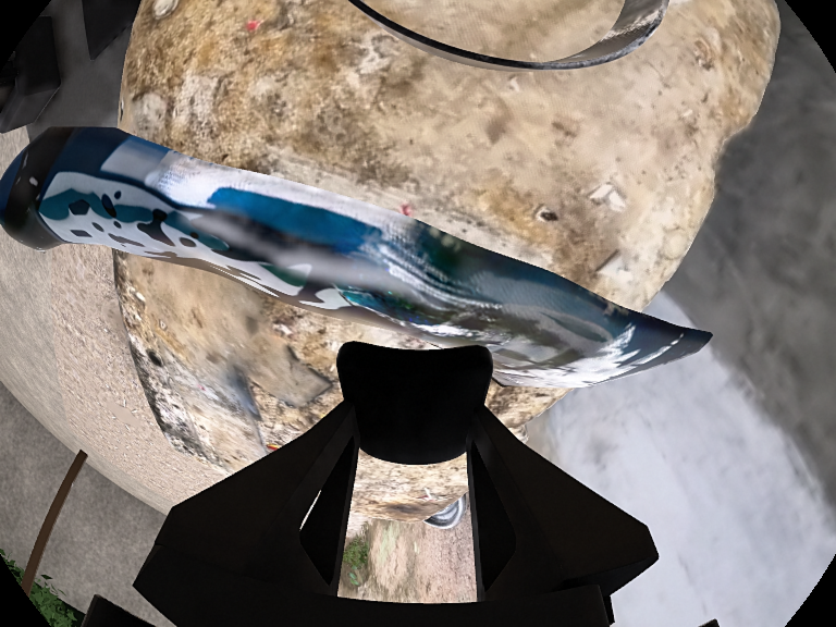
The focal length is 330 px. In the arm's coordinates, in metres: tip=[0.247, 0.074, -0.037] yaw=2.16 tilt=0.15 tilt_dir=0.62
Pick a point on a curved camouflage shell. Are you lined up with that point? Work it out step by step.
Curved camouflage shell: at (62, 189)
Spot straight below the gripper: (416, 326)
Gap right in the image ≈ -0.201 m
Gap up in the image ≈ 0.088 m
Image right, in the arm's axes = (cos(yaw), sin(yaw)) = (cos(2.16), sin(2.16)) = (-0.556, 0.831)
Image up, in the arm's axes = (-sin(yaw), cos(yaw)) = (-0.831, -0.556)
Move = gap right × image right + gap up × image up = -0.201 × (-0.556, 0.831) + 0.088 × (-0.831, -0.556) = (0.039, -0.216) m
Goal = tip + move = (0.247, 0.074) + (0.039, -0.216) = (0.286, -0.142) m
Length of the move = √(0.039² + (-0.216)²) = 0.219 m
Lined up (within 0.02 m)? 0.219 ≥ 0.02, so no
